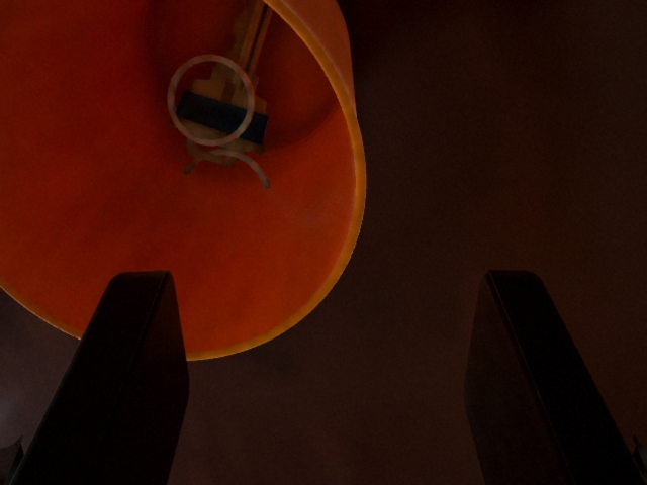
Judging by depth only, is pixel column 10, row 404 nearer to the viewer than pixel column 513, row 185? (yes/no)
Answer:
No
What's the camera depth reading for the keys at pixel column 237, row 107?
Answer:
About 180 mm
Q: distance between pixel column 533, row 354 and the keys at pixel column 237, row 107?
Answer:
About 128 mm
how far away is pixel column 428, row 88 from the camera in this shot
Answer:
About 191 mm
